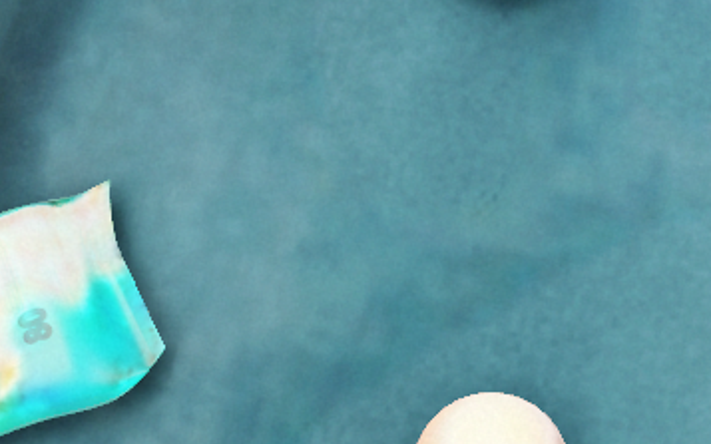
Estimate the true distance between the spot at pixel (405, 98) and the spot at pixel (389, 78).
1.2 cm
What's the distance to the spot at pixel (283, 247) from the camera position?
88.5 cm
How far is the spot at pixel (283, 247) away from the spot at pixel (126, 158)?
8.4 cm
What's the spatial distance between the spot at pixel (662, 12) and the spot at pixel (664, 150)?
6.5 cm
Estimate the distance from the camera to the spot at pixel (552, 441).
79.8 cm
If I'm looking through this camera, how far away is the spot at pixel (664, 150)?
87.9 cm
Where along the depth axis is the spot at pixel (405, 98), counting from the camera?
90.0 cm
